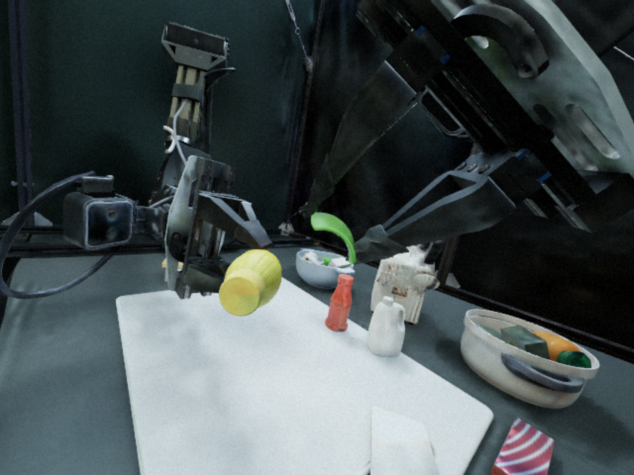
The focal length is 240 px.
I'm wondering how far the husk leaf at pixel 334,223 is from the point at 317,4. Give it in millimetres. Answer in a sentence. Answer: The 3D distance between the point at 317,4 and the husk leaf at pixel 334,223 comes to 1124mm.
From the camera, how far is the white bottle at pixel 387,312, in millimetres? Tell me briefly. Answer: The white bottle at pixel 387,312 sits 294mm from the camera.
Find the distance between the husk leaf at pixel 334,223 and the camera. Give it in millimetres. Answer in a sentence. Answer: From the viewpoint of this photo, the husk leaf at pixel 334,223 is 130mm away.
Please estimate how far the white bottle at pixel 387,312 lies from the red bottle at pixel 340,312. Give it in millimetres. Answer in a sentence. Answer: The vector from the white bottle at pixel 387,312 to the red bottle at pixel 340,312 has a length of 62mm.
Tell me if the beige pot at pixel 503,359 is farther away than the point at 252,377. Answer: yes
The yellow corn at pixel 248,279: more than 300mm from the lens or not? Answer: no
